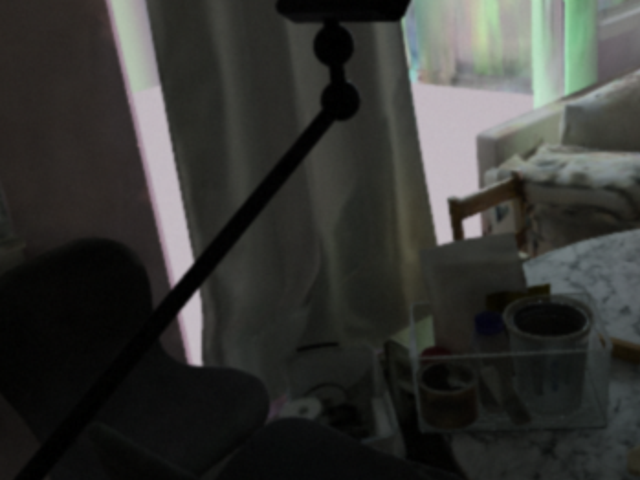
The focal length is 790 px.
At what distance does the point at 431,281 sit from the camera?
1.11m

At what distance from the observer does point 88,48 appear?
178.6cm

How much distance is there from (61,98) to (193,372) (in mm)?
703

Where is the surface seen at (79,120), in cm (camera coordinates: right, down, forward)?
(-55.9, -27.9, 181.0)

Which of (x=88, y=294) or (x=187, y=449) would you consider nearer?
(x=187, y=449)

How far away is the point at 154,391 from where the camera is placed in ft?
5.93

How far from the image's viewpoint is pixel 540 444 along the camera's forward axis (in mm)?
1030

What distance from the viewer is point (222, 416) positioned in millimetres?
1657

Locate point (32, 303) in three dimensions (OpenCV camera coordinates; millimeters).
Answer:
(-632, 139, 1703)

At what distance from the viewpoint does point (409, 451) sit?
2.18 metres

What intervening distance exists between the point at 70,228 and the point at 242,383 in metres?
0.56

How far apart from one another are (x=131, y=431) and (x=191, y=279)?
1.18 metres

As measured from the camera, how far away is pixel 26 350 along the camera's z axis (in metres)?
1.70

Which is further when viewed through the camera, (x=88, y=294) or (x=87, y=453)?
(x=88, y=294)

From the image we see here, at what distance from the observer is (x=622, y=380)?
1134 millimetres

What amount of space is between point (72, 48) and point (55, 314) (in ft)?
1.97

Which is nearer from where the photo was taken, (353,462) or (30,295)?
(353,462)
